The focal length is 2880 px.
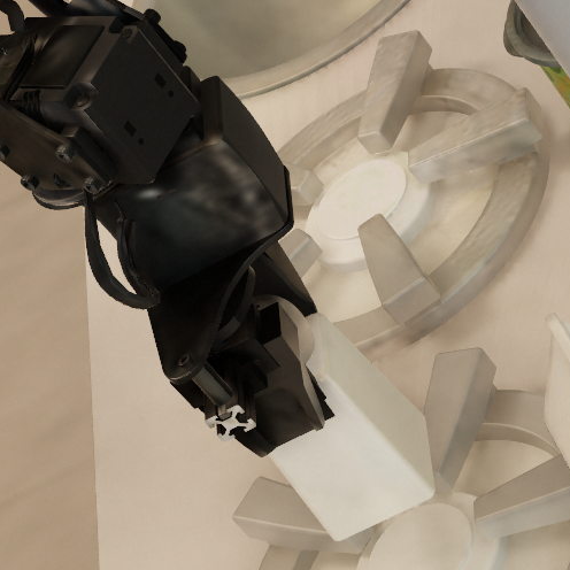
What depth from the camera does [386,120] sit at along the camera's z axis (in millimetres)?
1003

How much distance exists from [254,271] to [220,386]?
0.202 feet

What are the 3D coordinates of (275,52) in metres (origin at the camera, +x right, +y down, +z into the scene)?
(-0.004, -0.097, 1.197)

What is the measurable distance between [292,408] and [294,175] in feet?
0.715

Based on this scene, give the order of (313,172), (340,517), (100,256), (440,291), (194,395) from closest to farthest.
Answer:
1. (100,256)
2. (194,395)
3. (340,517)
4. (440,291)
5. (313,172)

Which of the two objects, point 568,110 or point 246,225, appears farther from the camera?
point 568,110

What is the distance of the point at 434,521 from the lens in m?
0.869

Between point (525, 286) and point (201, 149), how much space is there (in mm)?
216

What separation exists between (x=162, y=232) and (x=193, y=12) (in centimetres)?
43.7

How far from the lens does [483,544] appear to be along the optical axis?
2.805ft

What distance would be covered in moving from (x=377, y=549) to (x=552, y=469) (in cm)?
6.5

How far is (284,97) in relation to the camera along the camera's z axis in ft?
3.555

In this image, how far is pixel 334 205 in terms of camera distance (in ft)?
3.277

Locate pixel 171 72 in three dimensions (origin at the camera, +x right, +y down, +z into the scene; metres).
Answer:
(-0.029, -0.054, 0.734)

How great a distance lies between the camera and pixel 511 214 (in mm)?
952

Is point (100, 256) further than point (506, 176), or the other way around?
point (506, 176)

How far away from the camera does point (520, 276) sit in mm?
943

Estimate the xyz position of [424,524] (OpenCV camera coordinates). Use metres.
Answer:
(0.042, 0.072, 0.870)

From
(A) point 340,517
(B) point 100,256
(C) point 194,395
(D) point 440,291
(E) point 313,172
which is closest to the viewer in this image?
(B) point 100,256

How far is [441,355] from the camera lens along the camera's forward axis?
90.1 cm

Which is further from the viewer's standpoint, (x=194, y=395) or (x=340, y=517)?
(x=340, y=517)

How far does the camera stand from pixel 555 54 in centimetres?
70.1

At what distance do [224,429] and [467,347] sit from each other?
0.599 feet
